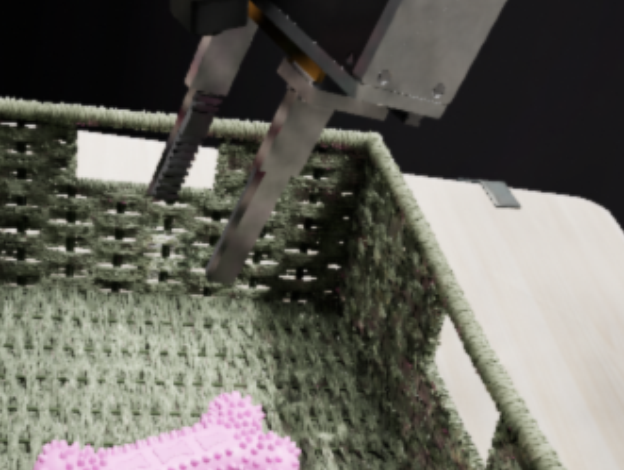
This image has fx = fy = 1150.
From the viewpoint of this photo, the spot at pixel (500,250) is 82.1 centimeters away.
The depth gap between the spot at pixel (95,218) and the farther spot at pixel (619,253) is 22.1 centimeters.
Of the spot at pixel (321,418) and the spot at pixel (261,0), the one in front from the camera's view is the spot at pixel (261,0).
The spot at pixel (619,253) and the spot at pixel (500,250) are 9.6 centimeters apart.
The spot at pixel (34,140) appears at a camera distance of 60.3 centimeters.
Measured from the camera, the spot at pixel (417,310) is 56.4 centimeters away.
